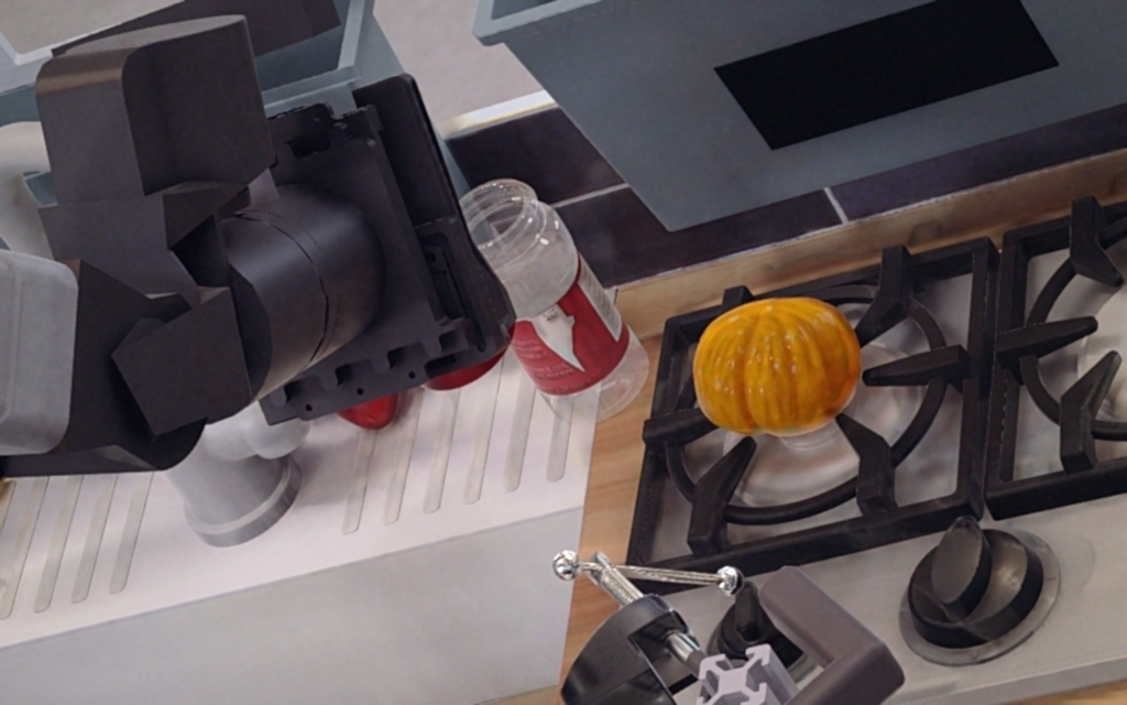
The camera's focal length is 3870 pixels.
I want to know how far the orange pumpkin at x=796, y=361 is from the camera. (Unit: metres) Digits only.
1.37
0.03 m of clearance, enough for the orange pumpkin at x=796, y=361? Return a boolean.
False
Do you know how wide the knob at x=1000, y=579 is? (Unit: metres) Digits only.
0.05
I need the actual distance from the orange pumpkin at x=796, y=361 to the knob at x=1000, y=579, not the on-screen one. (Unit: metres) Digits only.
0.12
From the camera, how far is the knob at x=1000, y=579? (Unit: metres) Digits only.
1.31
